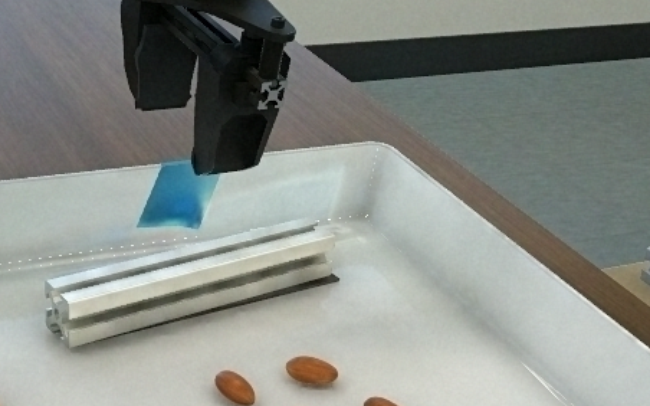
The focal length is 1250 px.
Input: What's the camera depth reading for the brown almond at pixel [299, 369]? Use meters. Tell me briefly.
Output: I'd say 0.452 meters.
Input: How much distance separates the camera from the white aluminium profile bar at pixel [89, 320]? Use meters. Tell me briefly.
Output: It's 0.466 meters away.
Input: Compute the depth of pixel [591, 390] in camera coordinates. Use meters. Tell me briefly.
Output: The depth is 0.450 meters.
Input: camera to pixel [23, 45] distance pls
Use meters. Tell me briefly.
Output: It's about 0.778 meters away.
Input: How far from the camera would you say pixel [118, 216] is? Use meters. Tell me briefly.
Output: Maybe 0.535 meters.
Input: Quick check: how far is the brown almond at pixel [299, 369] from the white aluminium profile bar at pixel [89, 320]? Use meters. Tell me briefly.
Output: Somewhere around 0.081 meters.
